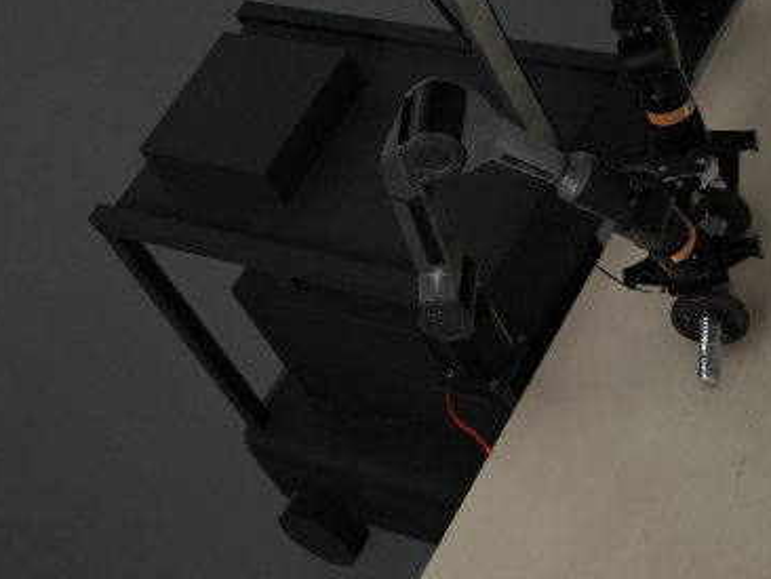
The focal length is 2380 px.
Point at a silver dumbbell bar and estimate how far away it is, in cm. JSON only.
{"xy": [713, 380], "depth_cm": 269.1}
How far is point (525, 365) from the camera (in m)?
3.313
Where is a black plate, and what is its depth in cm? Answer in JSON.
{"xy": [710, 302], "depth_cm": 272.6}
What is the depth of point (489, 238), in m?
3.037
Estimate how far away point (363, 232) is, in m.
3.137
